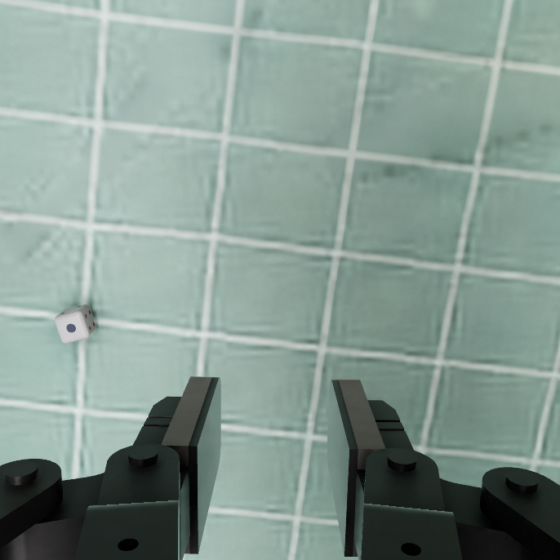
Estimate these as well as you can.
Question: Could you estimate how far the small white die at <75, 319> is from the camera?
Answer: 24.6 cm.

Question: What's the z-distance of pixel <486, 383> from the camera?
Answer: 26.4 cm.

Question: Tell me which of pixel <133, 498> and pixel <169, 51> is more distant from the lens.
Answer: Pixel <169, 51>.

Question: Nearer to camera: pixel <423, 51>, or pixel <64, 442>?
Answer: Pixel <423, 51>.

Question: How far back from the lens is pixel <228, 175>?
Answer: 24.4 cm.

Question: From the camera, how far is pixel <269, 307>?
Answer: 25.6 cm.

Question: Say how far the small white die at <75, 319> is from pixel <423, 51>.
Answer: 16.3 cm.

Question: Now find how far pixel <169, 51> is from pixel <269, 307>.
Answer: 10.3 cm.

